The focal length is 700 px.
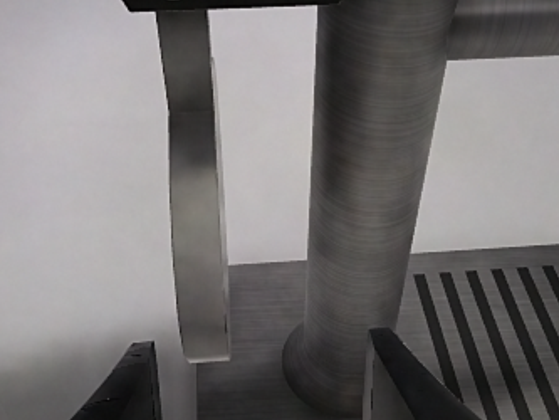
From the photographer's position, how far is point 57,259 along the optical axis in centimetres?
26.7

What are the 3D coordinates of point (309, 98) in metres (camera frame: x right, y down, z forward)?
(0.015, -0.055, 0.344)

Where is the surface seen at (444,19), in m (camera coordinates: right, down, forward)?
(0.029, -0.034, 0.124)

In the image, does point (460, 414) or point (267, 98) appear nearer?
point (460, 414)

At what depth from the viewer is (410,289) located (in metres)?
0.23

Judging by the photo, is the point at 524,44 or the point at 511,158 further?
the point at 511,158

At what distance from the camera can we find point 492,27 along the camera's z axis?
0.419 feet

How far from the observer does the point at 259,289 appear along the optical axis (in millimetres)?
233

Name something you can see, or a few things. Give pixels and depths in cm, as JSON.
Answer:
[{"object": "grey bar", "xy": [183, 98], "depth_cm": 13.5}]

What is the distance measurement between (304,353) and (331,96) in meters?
0.09

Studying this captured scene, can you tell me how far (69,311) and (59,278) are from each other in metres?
0.02

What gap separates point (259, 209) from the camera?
28.7cm

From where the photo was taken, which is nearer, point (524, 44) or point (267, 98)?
point (524, 44)

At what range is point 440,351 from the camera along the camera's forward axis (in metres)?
0.21

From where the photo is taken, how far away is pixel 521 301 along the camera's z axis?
22.9cm

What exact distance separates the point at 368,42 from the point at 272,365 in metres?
0.12

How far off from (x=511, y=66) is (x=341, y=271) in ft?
0.80

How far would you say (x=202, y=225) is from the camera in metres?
0.13
